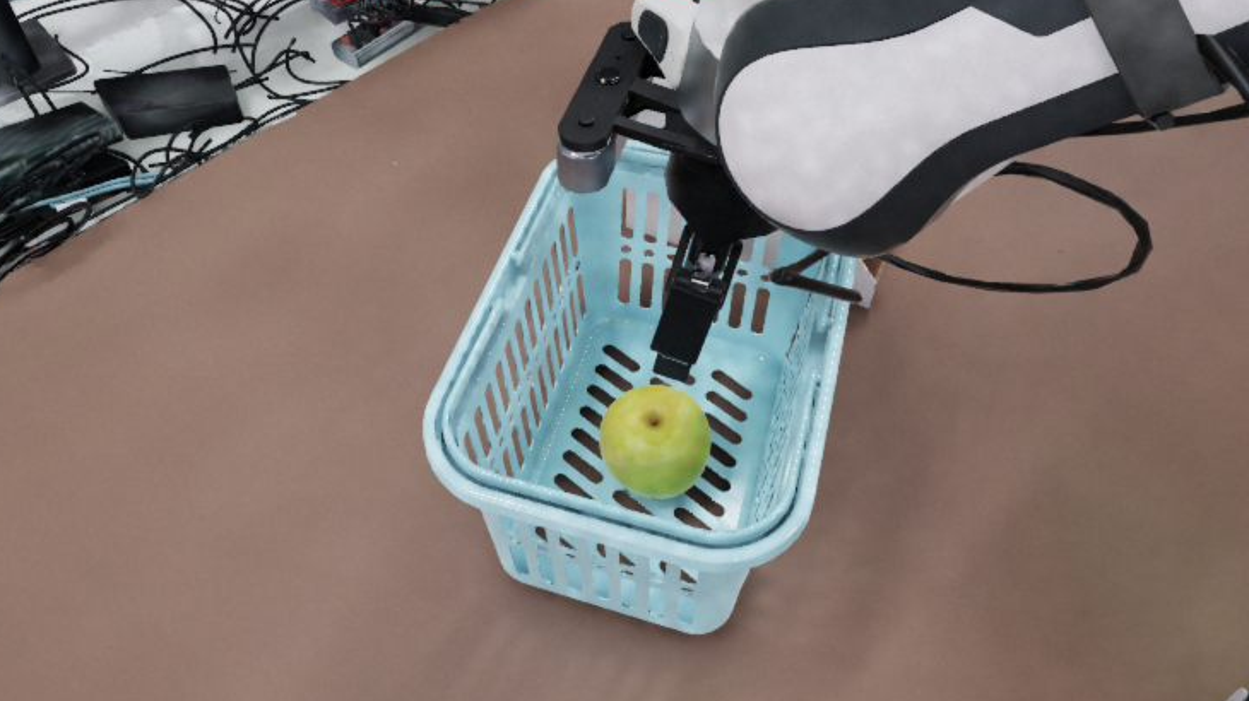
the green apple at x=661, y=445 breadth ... 8cm.
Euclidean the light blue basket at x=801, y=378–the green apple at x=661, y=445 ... 12cm.
